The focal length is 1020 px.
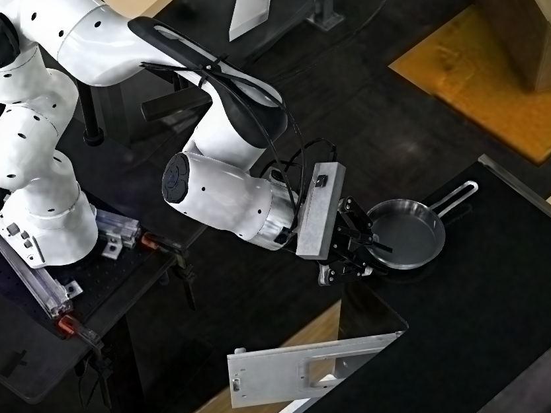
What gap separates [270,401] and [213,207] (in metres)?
0.379

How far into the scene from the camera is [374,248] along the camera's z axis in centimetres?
149.3

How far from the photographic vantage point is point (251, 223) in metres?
1.357

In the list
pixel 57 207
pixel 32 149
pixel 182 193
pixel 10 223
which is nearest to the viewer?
pixel 182 193

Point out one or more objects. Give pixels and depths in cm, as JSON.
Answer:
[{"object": "frying pan", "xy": [424, 226], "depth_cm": 156.0}]

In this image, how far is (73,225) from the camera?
1980 millimetres

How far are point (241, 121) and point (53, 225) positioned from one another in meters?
0.733

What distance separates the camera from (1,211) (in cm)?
211.4

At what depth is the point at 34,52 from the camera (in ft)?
5.433

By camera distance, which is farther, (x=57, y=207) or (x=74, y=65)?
(x=57, y=207)

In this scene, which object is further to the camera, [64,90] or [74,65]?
[64,90]

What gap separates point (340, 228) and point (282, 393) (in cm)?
28.0

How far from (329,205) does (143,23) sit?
1.176ft

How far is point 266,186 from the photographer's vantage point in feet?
4.499

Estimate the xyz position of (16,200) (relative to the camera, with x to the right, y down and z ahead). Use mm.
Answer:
(-521, -12, 2027)

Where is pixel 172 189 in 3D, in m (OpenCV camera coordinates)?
(-0.135, -0.023, 1.330)

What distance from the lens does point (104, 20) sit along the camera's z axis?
4.616 ft

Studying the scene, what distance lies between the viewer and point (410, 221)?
1.565 meters
